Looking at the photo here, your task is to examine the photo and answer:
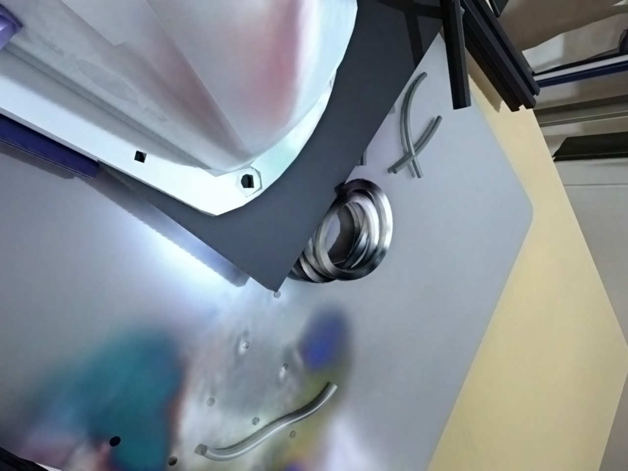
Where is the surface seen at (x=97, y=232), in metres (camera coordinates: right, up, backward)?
(-0.115, 0.001, -0.207)

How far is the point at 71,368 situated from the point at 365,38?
0.879ft

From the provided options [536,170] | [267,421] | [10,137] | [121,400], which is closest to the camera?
[10,137]

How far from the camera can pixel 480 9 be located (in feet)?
1.176

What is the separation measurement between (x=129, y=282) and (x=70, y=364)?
5.0cm

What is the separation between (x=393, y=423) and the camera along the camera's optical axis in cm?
36.0

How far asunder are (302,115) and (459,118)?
0.266m

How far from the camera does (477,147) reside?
0.407 meters

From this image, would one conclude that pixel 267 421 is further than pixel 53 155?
Yes

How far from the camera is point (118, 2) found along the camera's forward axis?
0.348ft

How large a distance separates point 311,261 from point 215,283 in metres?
0.063

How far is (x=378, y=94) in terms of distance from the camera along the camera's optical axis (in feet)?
0.910

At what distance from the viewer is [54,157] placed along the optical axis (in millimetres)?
174

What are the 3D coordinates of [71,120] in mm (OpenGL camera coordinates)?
(-103, 49, -167)

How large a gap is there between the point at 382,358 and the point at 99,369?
0.224 m

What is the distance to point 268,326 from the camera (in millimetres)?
273

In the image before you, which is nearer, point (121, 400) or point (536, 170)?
point (121, 400)

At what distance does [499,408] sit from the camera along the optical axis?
19.84 inches

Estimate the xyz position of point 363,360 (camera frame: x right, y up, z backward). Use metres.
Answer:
(0.042, -0.106, -0.331)

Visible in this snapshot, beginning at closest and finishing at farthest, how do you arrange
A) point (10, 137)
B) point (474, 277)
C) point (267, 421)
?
point (10, 137)
point (267, 421)
point (474, 277)

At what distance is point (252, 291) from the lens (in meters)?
0.264

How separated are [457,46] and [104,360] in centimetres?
30.3

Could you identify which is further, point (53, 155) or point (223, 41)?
point (53, 155)
